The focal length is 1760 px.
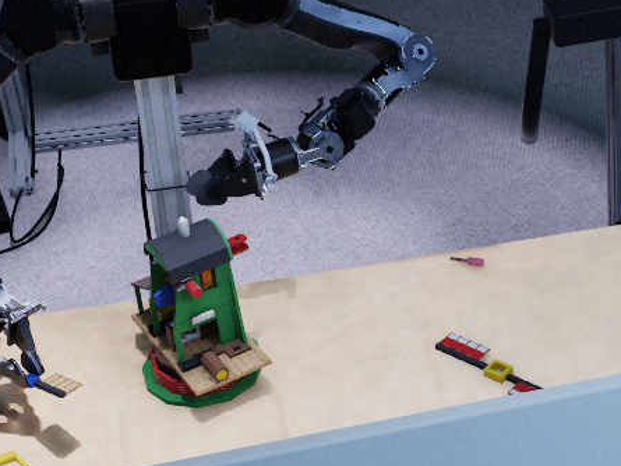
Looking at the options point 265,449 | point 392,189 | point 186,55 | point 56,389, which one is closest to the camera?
point 265,449

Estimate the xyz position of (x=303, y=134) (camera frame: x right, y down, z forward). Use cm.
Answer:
(-1.0, -14.5, 260.1)

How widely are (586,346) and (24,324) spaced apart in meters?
0.791

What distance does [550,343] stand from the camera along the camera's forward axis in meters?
2.512

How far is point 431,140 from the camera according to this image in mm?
4320

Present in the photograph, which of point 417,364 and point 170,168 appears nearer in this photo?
point 417,364

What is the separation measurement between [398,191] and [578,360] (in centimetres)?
170.7

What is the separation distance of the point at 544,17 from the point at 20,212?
1804mm

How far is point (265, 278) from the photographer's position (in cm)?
392.5

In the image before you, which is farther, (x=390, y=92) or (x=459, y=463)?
(x=390, y=92)

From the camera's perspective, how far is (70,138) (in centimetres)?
444.6

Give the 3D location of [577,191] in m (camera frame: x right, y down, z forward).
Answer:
(0.617, -0.095, 4.072)

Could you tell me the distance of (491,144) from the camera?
14.028 feet

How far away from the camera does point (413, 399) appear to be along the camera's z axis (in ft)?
8.020

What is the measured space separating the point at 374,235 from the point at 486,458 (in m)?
2.267

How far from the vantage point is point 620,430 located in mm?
1770

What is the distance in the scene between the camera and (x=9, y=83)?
4419mm
